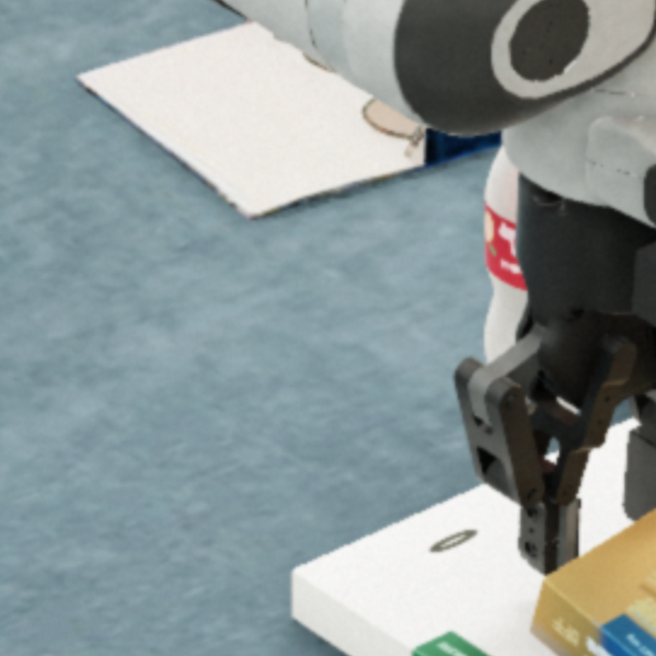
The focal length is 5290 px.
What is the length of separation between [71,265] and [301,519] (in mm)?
227

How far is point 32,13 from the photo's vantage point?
7.998 ft

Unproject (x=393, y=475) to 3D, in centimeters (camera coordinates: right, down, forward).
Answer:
(2.6, 5.8, 208.1)

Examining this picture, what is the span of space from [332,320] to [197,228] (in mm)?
99

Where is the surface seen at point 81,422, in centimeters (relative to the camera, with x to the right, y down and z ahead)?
(-9.9, 3.8, 212.1)

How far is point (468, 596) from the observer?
1964 mm

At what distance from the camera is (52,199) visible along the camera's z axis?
7.489ft

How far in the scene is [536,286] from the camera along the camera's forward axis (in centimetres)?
188.1

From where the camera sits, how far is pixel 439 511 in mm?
2015

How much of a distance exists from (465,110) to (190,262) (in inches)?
19.70

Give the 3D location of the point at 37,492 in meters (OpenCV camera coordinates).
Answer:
(-0.114, 0.065, 2.076)

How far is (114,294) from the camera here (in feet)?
7.25

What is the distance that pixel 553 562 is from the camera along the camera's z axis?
194.1 cm

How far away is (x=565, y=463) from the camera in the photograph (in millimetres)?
1912

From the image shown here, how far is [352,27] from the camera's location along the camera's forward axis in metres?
1.74
